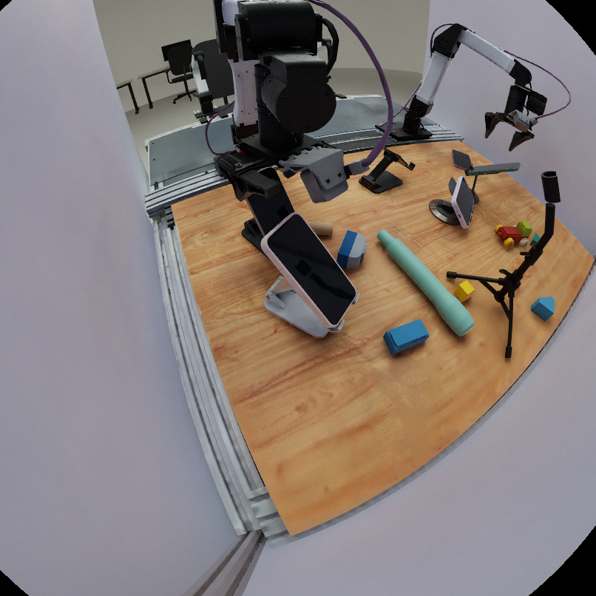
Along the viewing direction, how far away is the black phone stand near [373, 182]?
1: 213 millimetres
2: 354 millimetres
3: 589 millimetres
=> 3: 589 millimetres
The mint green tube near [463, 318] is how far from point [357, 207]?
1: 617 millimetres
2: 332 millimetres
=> 2: 332 millimetres
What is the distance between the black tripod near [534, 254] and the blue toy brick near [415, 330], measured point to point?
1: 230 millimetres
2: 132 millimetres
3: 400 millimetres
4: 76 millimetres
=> 1: 230 millimetres
